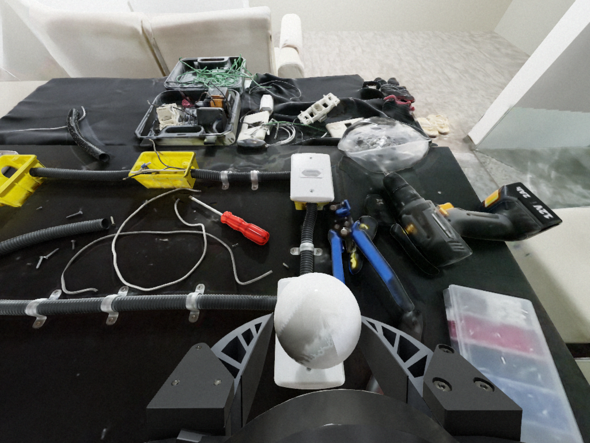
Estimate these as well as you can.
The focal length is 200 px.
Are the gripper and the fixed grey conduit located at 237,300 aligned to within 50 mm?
nope
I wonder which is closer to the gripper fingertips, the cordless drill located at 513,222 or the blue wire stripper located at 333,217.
Go with the blue wire stripper.
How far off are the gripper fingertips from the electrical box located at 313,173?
I estimate 280 mm.
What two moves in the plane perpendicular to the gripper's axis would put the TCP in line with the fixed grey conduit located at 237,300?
The in-plane displacement from the gripper axis to the fixed grey conduit located at 237,300 amounts to 93 mm left and 50 mm down.
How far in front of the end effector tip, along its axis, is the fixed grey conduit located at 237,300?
129 mm forward.
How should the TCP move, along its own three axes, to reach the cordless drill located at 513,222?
Go 336 mm right, 56 mm up and 174 mm forward.
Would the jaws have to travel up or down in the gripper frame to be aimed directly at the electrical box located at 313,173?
In the gripper's frame, pointing straight at the electrical box located at 313,173 requires the gripper to move up.
